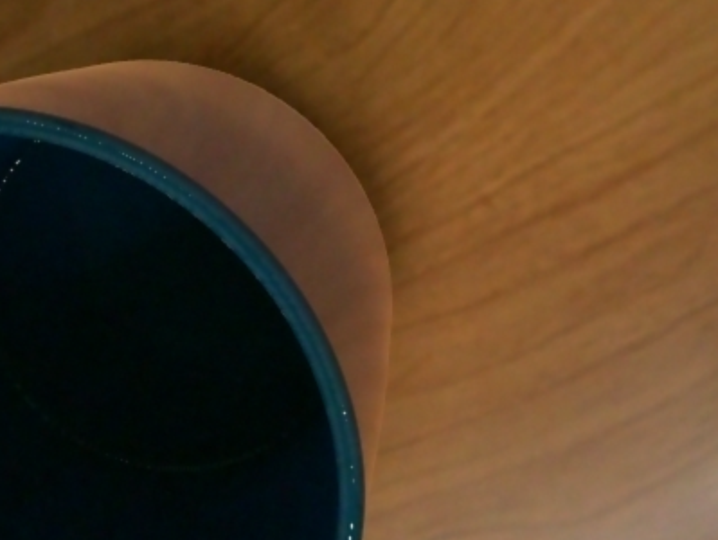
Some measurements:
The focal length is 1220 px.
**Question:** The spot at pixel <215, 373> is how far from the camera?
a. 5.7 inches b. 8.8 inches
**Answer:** b

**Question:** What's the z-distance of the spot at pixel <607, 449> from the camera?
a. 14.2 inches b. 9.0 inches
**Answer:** b

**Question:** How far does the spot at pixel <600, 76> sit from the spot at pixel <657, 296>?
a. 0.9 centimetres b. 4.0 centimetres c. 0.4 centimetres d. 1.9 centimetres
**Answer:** b

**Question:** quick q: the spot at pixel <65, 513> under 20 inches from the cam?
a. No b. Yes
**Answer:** b

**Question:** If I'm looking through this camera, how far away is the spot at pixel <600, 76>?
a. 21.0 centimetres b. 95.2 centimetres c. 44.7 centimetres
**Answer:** a

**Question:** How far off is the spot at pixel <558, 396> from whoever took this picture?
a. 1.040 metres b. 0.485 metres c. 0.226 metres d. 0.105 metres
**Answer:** c

